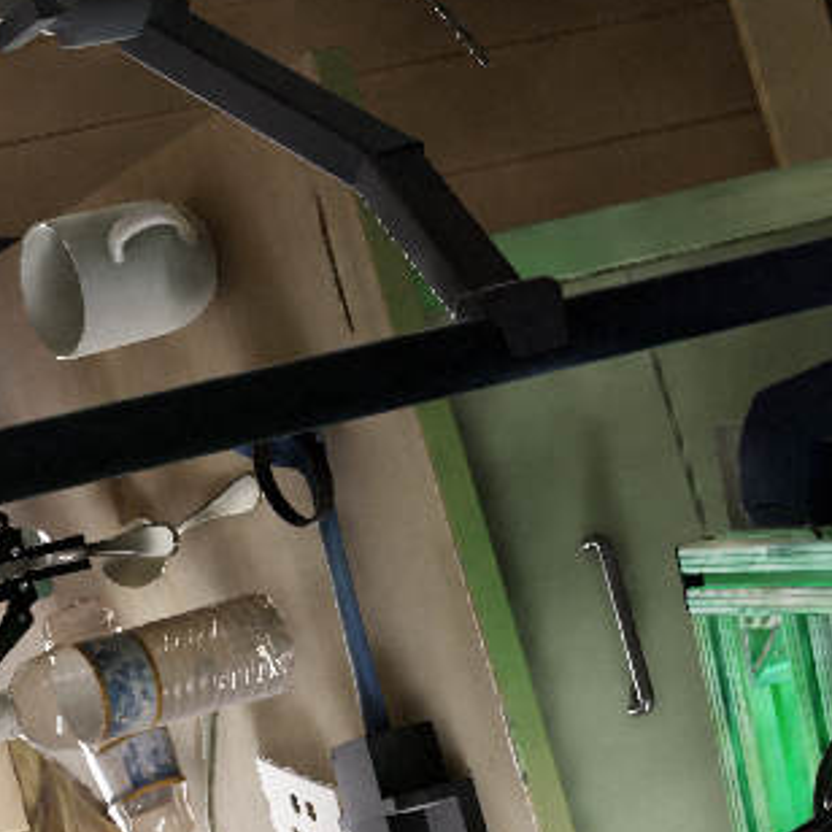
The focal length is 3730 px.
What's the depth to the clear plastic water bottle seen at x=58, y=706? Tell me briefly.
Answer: The clear plastic water bottle seen at x=58, y=706 sits about 2.19 m away.
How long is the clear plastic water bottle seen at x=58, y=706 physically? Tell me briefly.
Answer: About 0.18 m, I think.
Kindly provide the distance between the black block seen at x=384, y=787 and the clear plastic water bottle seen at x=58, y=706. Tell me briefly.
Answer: Estimated: 0.20 m.
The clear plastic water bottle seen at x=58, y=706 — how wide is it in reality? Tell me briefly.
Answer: 0.06 m wide.
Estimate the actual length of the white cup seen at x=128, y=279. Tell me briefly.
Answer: Around 0.12 m, longest side.
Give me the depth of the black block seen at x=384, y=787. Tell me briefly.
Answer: It's roughly 2.12 m from the lens.
